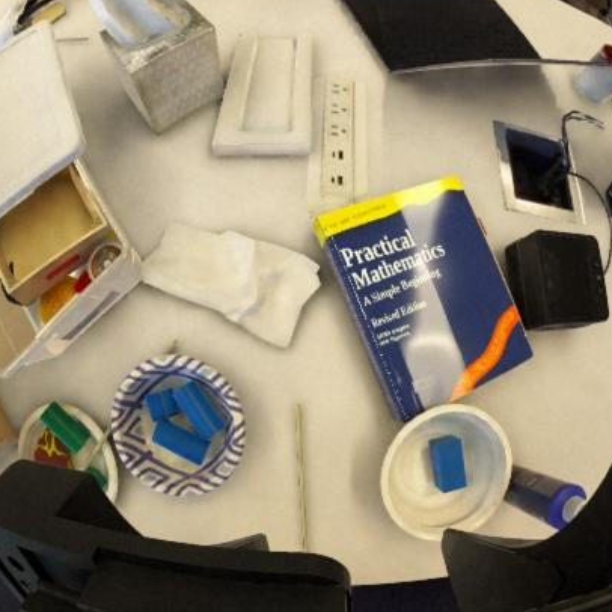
Quick one: is the white paper napkin under 20 cm wide?
yep
Between the grey tissue box at (x=181, y=82) and the blue block at (x=445, y=449), how far is it? [centimeters] Just the number.
53.1
What's the depth to the white paper napkin? [centimeters] Just the number.
40.2
